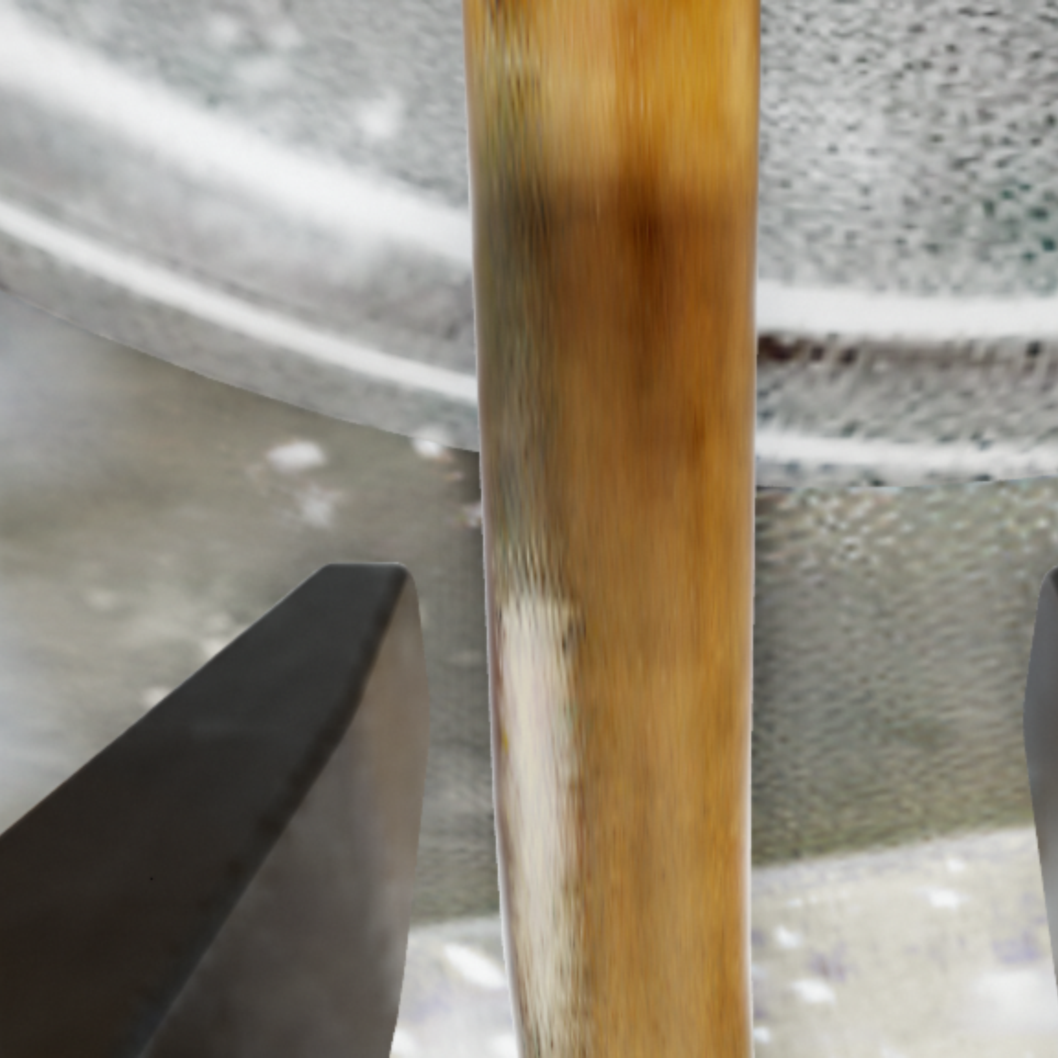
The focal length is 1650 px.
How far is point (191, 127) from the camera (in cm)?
8.3
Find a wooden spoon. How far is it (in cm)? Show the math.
Position in the image: (592, 726)
Opposite edges: (483, 529), (754, 529)
Span in pixels = 754 − 483 = 271 px
Actual span ≈ 1.4 cm
Distance = focal length × actual span / span in pixels = 1650 × 1.4 / 271 = 8.5 cm
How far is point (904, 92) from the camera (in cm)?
10.2
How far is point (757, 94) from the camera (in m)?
0.08
